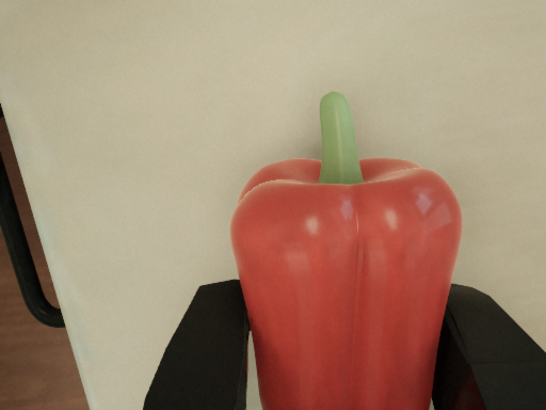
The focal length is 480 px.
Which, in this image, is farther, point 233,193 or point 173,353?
point 233,193

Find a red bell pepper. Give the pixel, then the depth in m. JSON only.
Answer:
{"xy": [326, 299], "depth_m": 0.083}

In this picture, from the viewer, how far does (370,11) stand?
0.400 ft

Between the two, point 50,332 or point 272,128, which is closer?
point 272,128

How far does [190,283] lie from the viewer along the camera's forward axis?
0.454ft

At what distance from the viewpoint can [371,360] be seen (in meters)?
0.089

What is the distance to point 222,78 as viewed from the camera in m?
0.128

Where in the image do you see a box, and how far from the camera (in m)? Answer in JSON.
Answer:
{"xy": [42, 309], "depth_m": 0.208}

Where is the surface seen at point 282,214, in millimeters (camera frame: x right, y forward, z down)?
(2, 82, 2)

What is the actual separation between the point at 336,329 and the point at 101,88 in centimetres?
9.0

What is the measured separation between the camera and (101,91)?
0.131 meters

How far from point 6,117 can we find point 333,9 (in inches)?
3.68

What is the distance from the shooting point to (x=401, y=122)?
12.6 cm

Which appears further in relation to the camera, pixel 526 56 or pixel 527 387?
pixel 526 56

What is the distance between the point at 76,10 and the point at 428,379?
12.3 centimetres

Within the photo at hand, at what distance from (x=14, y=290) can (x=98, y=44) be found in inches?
7.02

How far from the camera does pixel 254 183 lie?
102 millimetres

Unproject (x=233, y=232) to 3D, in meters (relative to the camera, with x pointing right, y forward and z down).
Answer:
(-0.007, 0.089, 0.005)

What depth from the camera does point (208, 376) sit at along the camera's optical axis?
3.30 inches
